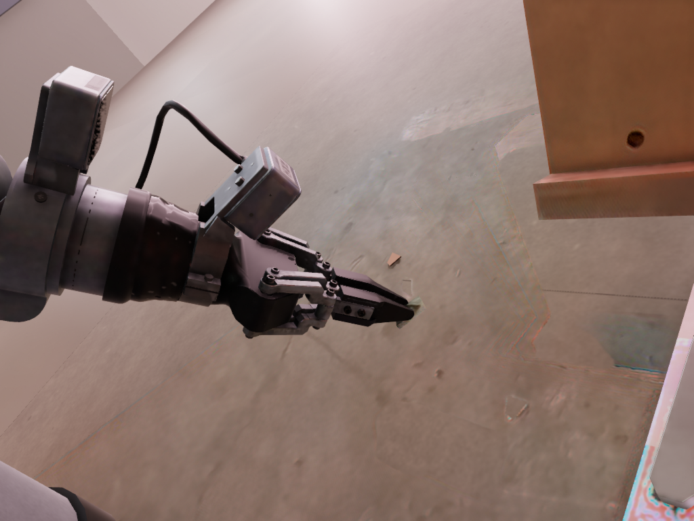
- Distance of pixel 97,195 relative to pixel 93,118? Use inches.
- 2.0 inches
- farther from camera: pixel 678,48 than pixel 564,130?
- no
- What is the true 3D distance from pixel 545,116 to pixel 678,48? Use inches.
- 2.9 inches
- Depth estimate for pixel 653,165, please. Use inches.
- 11.5 inches
